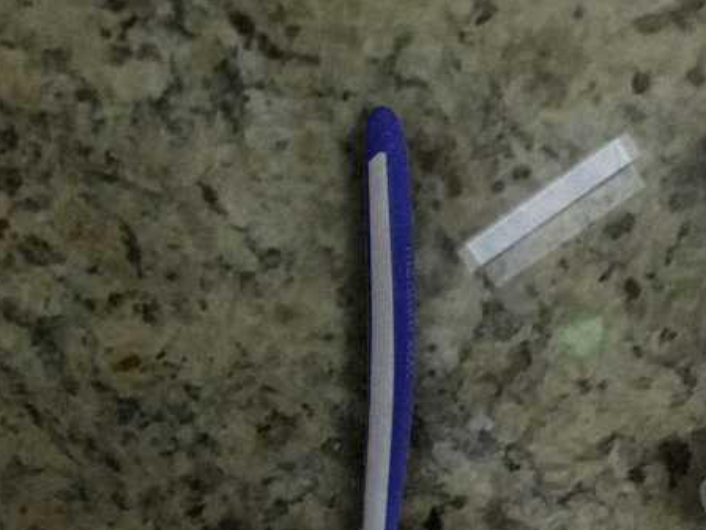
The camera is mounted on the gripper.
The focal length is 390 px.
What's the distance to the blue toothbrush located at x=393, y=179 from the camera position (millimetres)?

82 mm

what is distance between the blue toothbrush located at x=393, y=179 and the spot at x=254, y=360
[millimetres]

57 mm

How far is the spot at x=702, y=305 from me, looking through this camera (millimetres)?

95 mm

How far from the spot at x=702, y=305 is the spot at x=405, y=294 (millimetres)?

76 mm

